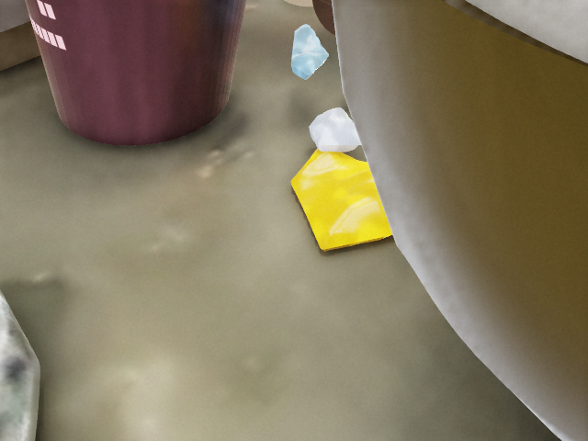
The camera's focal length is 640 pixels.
<question>Find the distance between the surface at x=250, y=389 and the camera.</question>
<answer>11.9 in</answer>
<question>Tell me the distance between the camera and the surface at x=4, y=243.</question>
<answer>14.7 in</answer>
<question>Is the surface at x=135, y=37 further back in the scene than the surface at x=527, y=113?</question>
<answer>yes</answer>
<question>Need to know the nearer one: the surface at x=3, y=436 or the surface at x=131, y=259.</question>
<answer>the surface at x=3, y=436</answer>
<question>Looking at this photo, what's the depth of the surface at x=579, y=303?</question>
<answer>6.4 in</answer>
